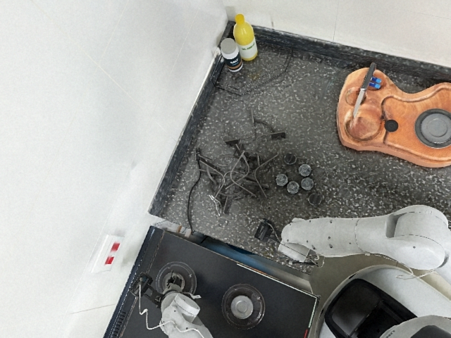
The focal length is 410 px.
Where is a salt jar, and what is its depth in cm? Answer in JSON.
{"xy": [234, 58], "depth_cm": 146.1}
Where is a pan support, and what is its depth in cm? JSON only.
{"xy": [210, 166], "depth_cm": 136.5}
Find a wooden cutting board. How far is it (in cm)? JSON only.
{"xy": [410, 107], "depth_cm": 136.4}
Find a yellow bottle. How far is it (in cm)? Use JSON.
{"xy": [242, 29], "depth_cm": 137.6}
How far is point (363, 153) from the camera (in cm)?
141.2
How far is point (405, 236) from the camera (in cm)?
84.0
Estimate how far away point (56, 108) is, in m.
0.821
